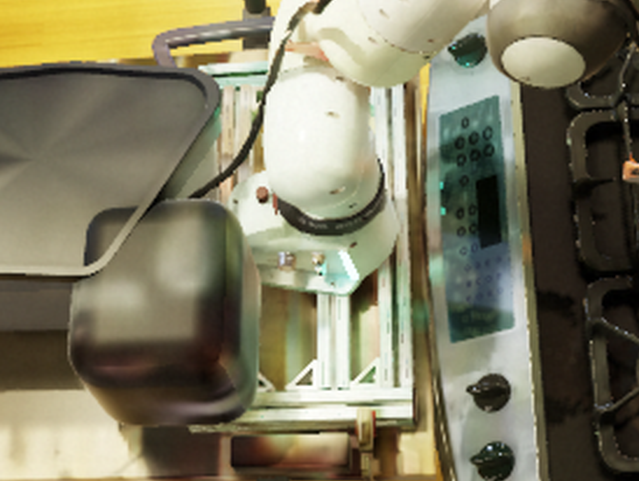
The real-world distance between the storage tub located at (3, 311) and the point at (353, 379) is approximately 0.4 m.
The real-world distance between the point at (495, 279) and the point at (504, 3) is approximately 0.6 m.
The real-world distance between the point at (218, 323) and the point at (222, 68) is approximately 0.5 m.
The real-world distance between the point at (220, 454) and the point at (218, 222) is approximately 0.3 m.
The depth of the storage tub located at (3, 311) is 1.7 m.
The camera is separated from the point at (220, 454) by 1.7 m.
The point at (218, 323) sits 1.5 m from the camera.
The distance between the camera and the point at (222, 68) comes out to 1.9 m.
